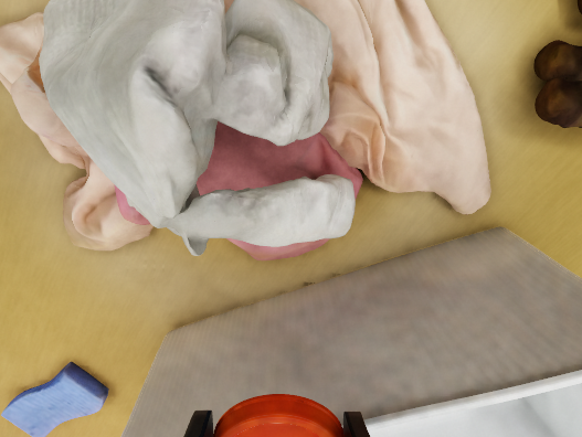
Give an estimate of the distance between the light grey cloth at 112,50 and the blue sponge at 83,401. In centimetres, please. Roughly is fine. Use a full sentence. distance from the light grey cloth at 112,50 to the blue sponge at 83,401 is roughly 41 centimetres
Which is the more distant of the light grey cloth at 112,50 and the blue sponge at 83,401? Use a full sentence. Of the light grey cloth at 112,50 and the blue sponge at 83,401, the camera is farther from the blue sponge.
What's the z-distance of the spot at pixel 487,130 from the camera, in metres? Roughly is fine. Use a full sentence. The z-distance from the camera to the spot at pixel 487,130 is 0.27 metres.
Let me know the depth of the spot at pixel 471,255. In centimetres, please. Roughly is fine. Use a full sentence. The spot at pixel 471,255 lies at roughly 28 centimetres from the camera.
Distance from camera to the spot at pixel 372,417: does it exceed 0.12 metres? Yes
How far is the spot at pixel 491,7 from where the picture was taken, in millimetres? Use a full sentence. From where the picture was taken, the spot at pixel 491,7 is about 236 millimetres away.
